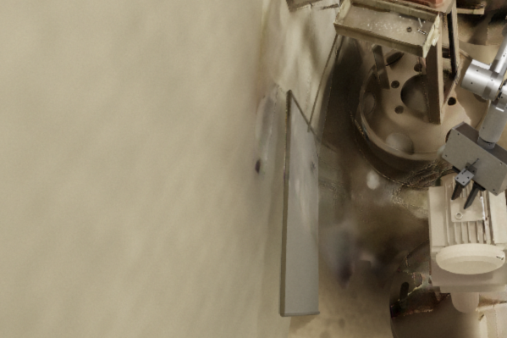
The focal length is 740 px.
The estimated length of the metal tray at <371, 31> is 0.32 metres.
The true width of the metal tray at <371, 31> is 0.15 metres.
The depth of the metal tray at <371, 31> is 2.31 metres.
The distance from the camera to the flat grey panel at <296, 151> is 2.59 metres.
